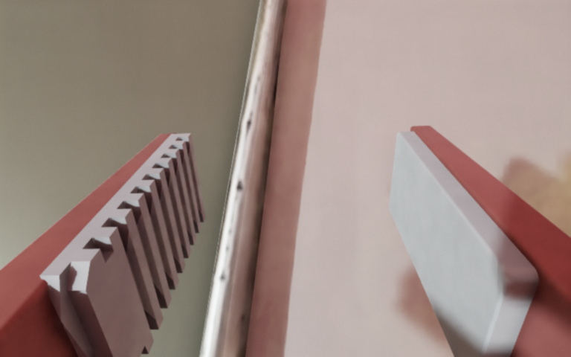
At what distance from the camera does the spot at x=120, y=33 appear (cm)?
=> 18.7 cm
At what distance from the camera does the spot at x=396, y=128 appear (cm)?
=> 18.9 cm
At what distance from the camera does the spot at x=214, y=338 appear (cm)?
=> 12.1 cm
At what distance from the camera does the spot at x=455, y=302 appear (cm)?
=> 4.4 cm
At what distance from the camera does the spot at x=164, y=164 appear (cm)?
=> 5.7 cm
